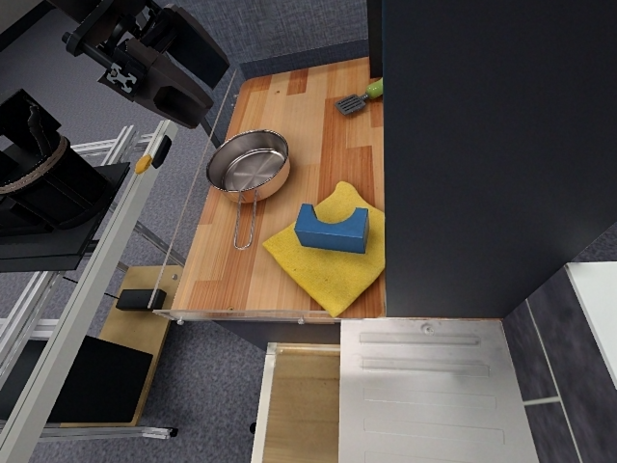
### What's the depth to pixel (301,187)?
Estimated at 33.6 cm.

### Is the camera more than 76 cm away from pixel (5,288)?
Yes

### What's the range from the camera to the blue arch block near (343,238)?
Close to 25.0 cm.

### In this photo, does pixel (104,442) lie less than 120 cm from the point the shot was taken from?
Yes

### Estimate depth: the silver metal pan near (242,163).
It's roughly 37.8 cm from the lens.

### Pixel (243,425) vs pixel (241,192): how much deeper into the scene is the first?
43.8 cm.

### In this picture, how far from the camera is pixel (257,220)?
Looks like 32.4 cm.

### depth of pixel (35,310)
Pixel (35,310) sits about 34.0 cm away.

